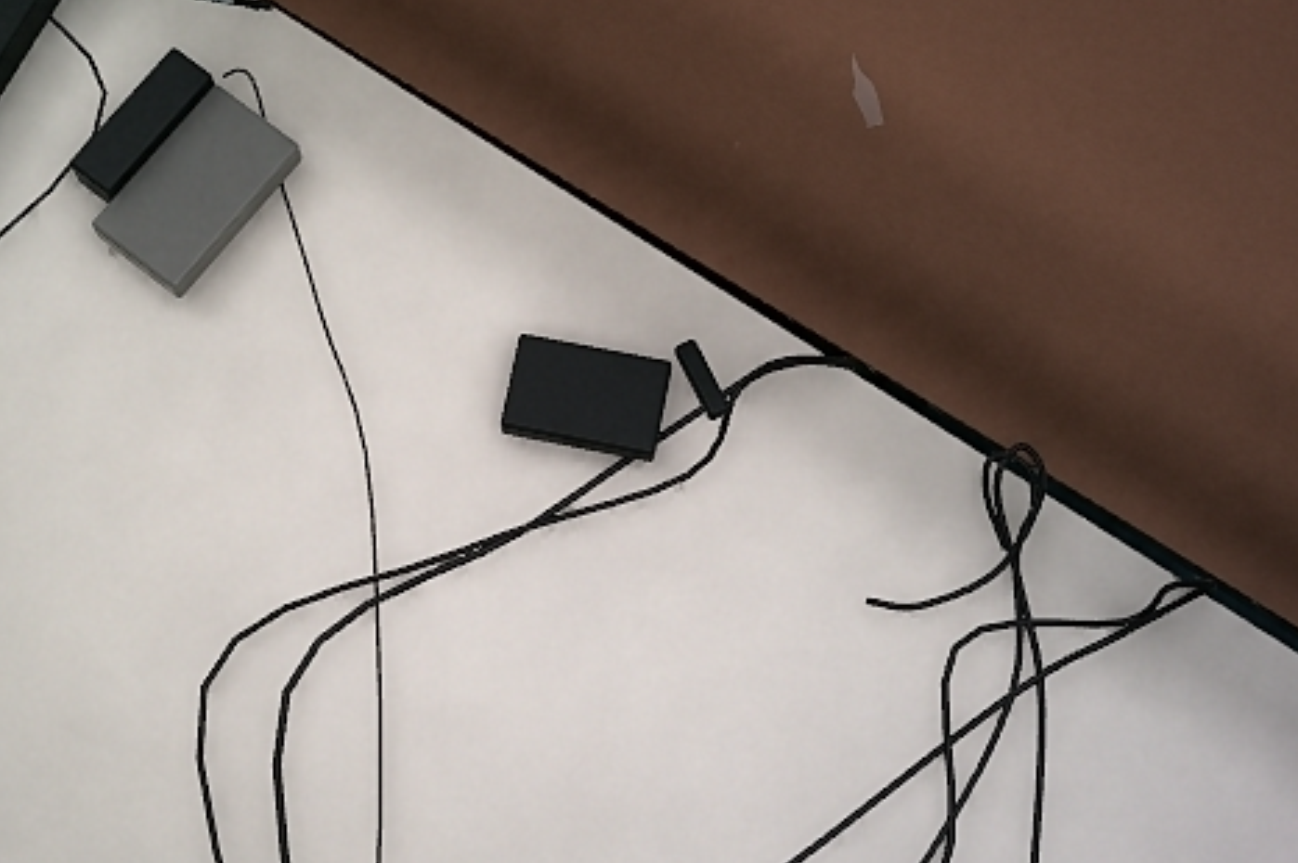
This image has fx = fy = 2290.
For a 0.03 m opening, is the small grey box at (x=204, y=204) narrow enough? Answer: no
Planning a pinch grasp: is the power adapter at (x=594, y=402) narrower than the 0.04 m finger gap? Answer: no
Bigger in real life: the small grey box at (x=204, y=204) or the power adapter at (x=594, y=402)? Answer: the small grey box
